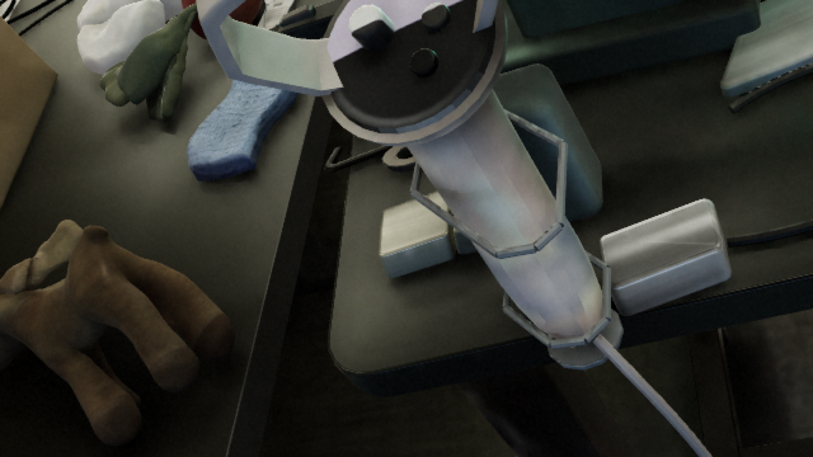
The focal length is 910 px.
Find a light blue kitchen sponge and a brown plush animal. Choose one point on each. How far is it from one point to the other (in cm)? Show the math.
Light blue kitchen sponge: at (252, 104), depth: about 74.5 cm
Brown plush animal: at (134, 306), depth: about 55.7 cm
Gap across the image: about 15.5 cm
Depth gap = 74.5 - 55.7 = 18.8 cm
Distance = sqrt(gap across the image^2 + depth gap^2) = sqrt(15.5^2 + 18.8^2) = 24.4 cm
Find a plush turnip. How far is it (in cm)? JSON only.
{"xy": [161, 71], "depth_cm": 82.0}
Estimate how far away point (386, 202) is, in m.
0.419
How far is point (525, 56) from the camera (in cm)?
40.1
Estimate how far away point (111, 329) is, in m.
0.663
